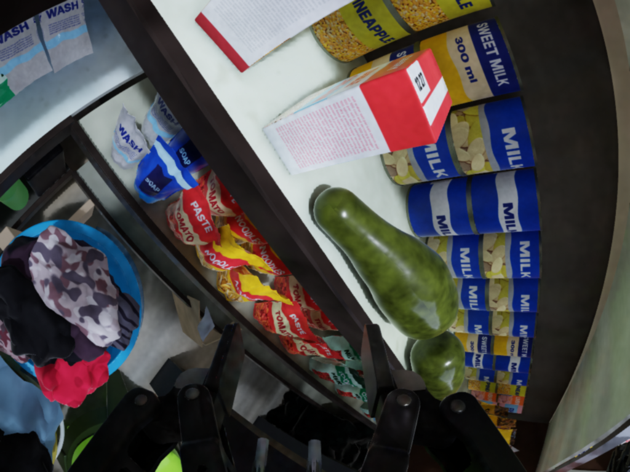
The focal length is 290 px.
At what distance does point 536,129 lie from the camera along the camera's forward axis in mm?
238

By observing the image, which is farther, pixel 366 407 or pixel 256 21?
pixel 366 407

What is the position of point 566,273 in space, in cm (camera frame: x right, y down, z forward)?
(38.2, 5.8, 32.7)

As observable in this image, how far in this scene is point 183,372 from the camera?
3.82 inches

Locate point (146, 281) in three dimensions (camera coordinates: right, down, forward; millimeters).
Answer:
(-518, 139, 792)

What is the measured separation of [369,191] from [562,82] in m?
0.239

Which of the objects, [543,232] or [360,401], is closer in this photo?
[543,232]

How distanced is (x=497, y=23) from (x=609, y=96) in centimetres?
15.4

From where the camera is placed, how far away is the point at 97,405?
615 millimetres

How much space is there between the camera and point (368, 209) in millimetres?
209

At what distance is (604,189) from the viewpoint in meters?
0.221

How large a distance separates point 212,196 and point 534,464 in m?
1.328

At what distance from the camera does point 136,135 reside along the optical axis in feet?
0.988

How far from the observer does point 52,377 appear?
27.7 centimetres

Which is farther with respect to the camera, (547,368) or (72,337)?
(547,368)

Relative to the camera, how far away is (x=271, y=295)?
0.436 m

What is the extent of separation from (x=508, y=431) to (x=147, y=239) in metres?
0.902
